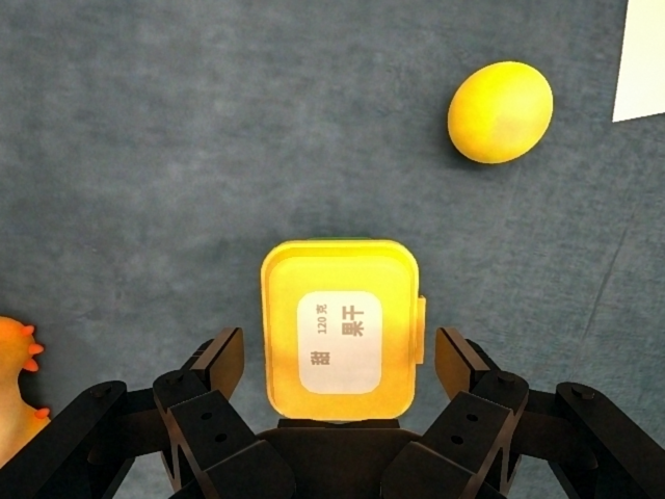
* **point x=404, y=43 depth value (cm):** 19
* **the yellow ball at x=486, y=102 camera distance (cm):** 16
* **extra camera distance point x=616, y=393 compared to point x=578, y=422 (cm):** 15
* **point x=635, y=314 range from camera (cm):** 22
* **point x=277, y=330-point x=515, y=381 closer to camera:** point x=515, y=381
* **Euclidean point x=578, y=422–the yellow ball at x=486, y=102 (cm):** 14
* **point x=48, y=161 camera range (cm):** 21
